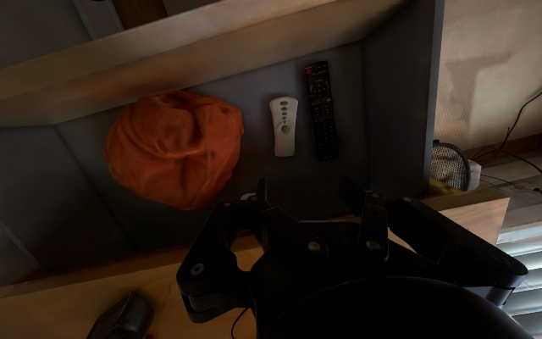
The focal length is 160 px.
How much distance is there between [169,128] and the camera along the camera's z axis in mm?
238

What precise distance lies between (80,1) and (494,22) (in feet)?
5.625

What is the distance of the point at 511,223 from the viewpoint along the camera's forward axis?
616mm

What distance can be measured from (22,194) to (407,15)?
0.728 meters

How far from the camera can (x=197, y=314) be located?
6.9 cm

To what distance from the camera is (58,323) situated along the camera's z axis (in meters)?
0.272

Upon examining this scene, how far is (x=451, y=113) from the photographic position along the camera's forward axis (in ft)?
2.912

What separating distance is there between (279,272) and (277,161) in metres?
0.358

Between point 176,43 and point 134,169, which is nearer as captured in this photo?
point 176,43

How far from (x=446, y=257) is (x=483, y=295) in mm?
17

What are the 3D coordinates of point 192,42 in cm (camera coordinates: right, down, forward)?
(-8.9, -14.4, 18.6)

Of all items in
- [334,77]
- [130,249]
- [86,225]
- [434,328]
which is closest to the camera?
[434,328]

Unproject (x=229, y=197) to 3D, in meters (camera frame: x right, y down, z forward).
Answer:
(-0.116, 0.078, 0.452)

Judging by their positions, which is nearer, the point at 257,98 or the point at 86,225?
the point at 257,98

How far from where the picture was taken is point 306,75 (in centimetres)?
33.5

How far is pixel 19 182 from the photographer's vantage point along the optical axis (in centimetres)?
31.6

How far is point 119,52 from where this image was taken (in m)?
0.185
